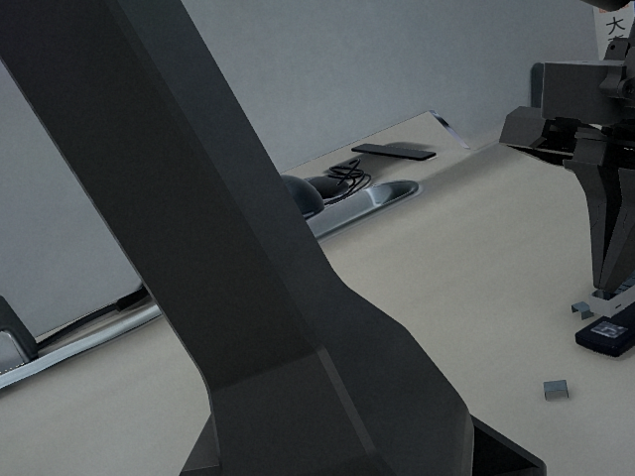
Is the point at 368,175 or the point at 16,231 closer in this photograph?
the point at 16,231

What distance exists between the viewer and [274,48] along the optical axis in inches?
30.80

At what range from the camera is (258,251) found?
0.754ft

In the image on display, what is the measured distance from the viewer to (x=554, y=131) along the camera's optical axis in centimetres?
59.7

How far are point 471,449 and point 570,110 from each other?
266 millimetres

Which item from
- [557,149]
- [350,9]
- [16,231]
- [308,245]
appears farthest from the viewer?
[350,9]

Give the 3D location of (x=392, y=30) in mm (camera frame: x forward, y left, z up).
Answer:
(855, -70, 193)

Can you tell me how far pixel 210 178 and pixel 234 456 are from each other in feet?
0.248

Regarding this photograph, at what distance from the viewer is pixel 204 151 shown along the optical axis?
22.2cm

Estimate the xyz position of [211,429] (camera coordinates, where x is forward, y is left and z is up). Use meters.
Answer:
(0.267, 0.031, -0.056)

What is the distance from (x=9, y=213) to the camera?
0.675m

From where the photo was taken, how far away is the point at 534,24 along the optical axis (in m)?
0.965

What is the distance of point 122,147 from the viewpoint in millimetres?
224

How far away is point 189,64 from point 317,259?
0.214 feet

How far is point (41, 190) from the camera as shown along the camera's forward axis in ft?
2.249

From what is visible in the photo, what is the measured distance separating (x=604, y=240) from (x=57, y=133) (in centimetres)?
39.4

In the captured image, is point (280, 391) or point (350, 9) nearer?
point (280, 391)
